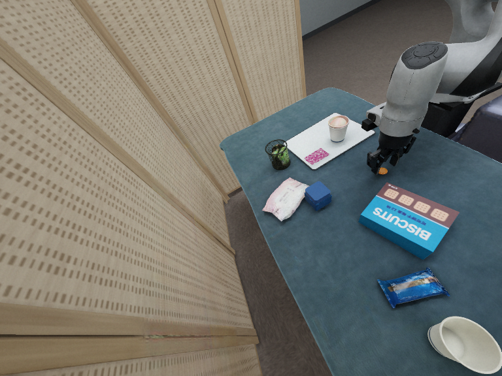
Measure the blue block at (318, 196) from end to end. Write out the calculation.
Physical size: about 8.2 cm
Endpoints: (311, 184), (324, 206)
Size in pixels = sqrt((324 - 311)^2 + (206 - 184)^2) = 26 px
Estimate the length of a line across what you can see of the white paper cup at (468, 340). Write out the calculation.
Physical size: about 7.3 cm
Endpoints: (458, 362), (477, 323)
Size in pixels = sqrt((477 - 458)^2 + (362 - 323)^2) = 43 px
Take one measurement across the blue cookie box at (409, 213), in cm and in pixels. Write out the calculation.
Physical size: about 14.4 cm
Endpoints: (393, 242), (420, 195)
Size in pixels = sqrt((420 - 393)^2 + (242 - 195)^2) = 54 px
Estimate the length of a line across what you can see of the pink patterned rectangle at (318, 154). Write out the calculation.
Physical size: about 8.6 cm
Endpoints: (307, 161), (325, 151)
Size in pixels = sqrt((325 - 307)^2 + (161 - 151)^2) = 21 px
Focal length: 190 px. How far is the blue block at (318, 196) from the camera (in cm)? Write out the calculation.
Depth = focal length * physical size / size in pixels = 190 * 8.2 / 26 = 59.9 cm
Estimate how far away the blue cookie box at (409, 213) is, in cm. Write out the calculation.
Depth = focal length * physical size / size in pixels = 190 * 14.4 / 54 = 50.7 cm
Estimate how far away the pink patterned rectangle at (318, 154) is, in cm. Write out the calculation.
Depth = focal length * physical size / size in pixels = 190 * 8.6 / 21 = 77.8 cm
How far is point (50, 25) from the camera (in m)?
0.52
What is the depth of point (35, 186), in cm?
31.7
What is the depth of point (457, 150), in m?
0.60
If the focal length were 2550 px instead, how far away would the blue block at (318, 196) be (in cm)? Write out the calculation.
Depth = focal length * physical size / size in pixels = 2550 * 8.2 / 26 = 804.2 cm
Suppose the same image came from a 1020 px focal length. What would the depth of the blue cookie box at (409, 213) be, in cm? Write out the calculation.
Depth = focal length * physical size / size in pixels = 1020 * 14.4 / 54 = 272.0 cm
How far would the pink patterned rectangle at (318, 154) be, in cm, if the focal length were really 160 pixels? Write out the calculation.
Depth = focal length * physical size / size in pixels = 160 * 8.6 / 21 = 65.5 cm
